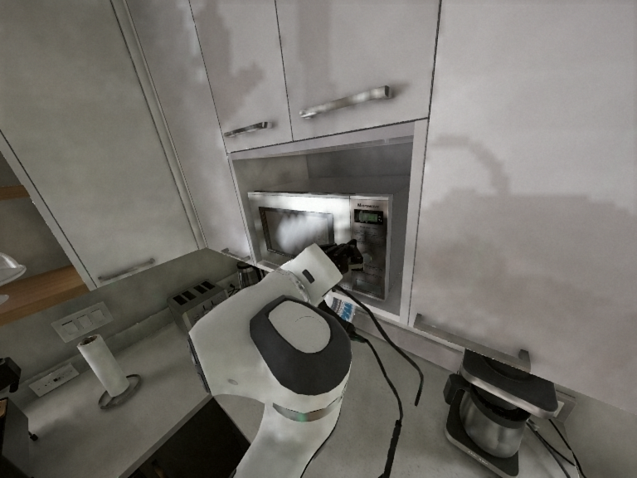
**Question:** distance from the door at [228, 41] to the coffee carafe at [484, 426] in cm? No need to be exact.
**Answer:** Around 121 centimeters

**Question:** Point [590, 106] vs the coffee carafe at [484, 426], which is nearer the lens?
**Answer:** Point [590, 106]

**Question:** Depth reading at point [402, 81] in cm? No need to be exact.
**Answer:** Around 31 centimeters

